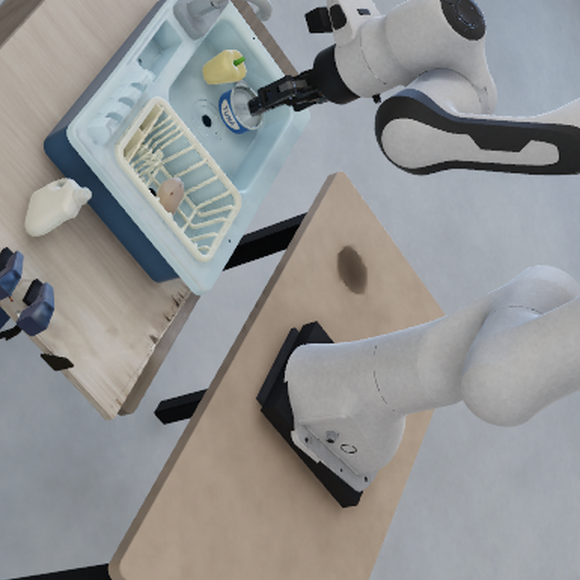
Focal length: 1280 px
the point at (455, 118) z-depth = 1.4 meters
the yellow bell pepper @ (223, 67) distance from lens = 1.7 meters
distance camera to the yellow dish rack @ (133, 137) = 1.5 meters
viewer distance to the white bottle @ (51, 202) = 1.4 meters
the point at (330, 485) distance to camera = 1.8 meters
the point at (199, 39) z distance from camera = 1.7 meters
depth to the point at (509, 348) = 1.5 meters
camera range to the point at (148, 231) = 1.5 meters
